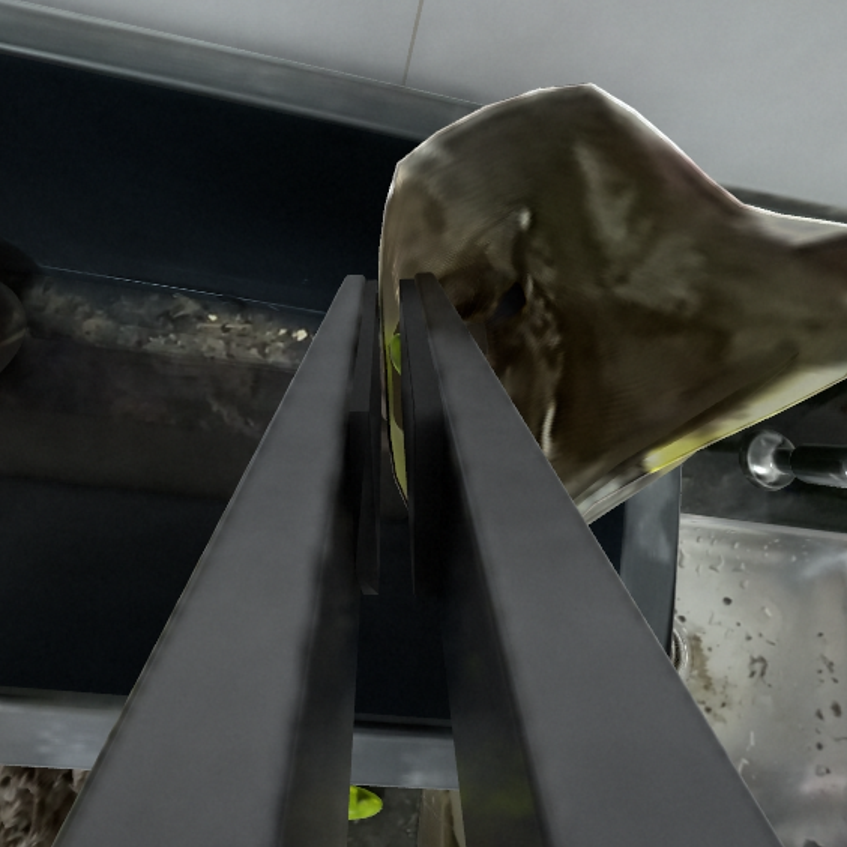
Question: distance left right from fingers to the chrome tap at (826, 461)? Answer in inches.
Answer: 12.8 right

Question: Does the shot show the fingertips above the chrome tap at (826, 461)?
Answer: yes

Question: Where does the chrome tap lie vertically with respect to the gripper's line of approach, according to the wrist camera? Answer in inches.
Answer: 6.5 down

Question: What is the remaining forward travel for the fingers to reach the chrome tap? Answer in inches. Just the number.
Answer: 6.8

